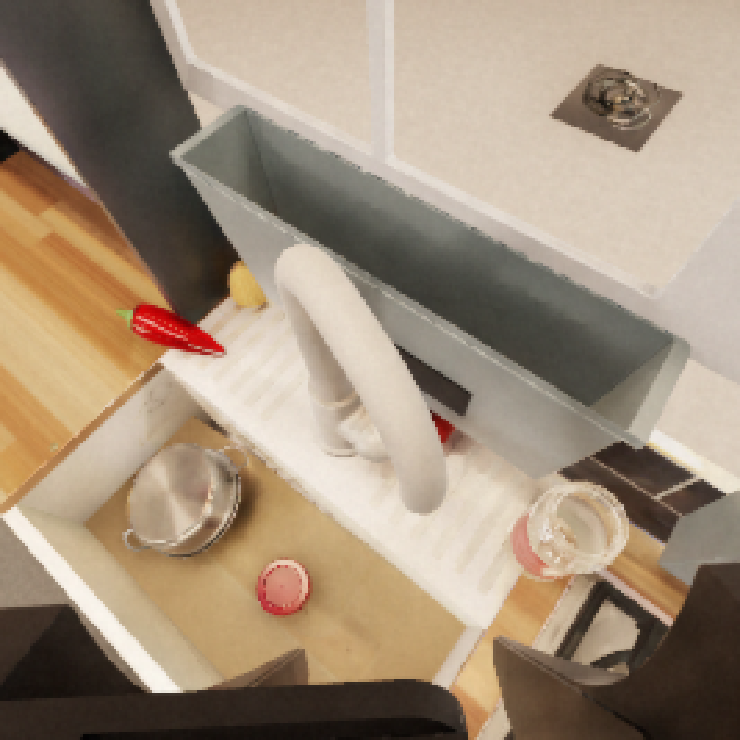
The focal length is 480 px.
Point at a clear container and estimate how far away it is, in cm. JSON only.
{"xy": [580, 519], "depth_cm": 29.2}
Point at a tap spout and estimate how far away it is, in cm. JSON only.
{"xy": [309, 286], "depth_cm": 15.4}
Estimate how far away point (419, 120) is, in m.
1.337
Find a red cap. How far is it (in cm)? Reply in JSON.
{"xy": [292, 588], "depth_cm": 39.1}
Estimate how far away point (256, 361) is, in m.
0.395
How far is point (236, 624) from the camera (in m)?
0.395
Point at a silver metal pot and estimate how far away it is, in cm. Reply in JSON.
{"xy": [203, 486], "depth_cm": 39.8}
